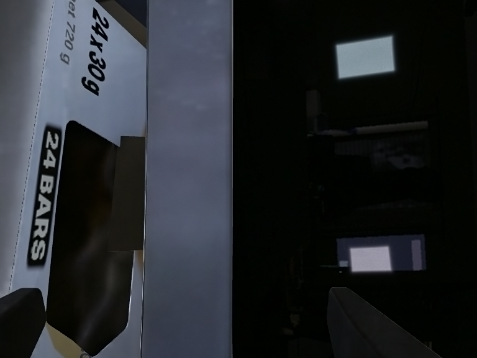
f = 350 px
(1) How much more must the gripper move forward for its fingers to be level with the dark grey box lid seen at (186, 122) (cm)? No need to be exact.
Solution: 5
(2) Which direction, left or right, aligns the end effector with the spot at pixel (102, 337)?
Solution: left
(3) Gripper-to-dark grey box lid seen at (186, 122) alignment offset, please. I need it in cm. No need to be exact.
Solution: left 1, then up 4
(4) Must the end effector translate rightward to align with the spot at pixel (398, 235)?
Solution: Yes.
(5) how far sideways is the spot at pixel (367, 168) from the tool tip
I need it in cm. No need to be exact.
Solution: right 15
(6) how far do the fingers have to go forward to get to the spot at pixel (398, 235)
I need it in cm. No need to be exact.
Solution: 27
(7) Looking at this wrist-camera photo, should the end effector go up or down to be pointed right at the spot at pixel (102, 337)?
Solution: down
